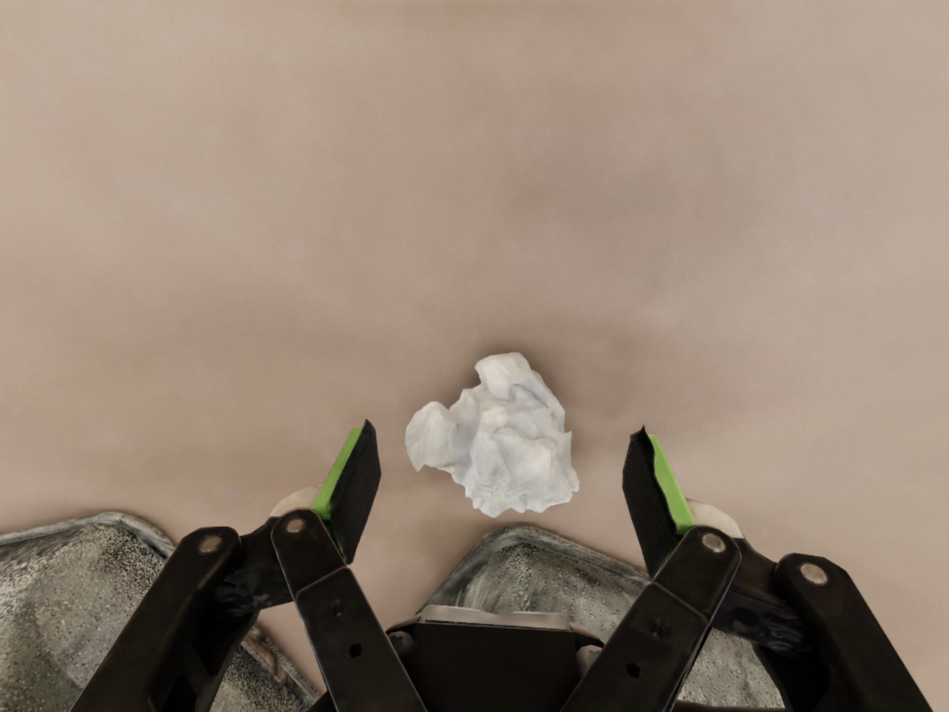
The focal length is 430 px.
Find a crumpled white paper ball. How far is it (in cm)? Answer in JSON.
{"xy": [520, 423], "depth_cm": 14.1}
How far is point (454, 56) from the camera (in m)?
0.123
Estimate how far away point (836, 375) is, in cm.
16.1
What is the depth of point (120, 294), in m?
0.169
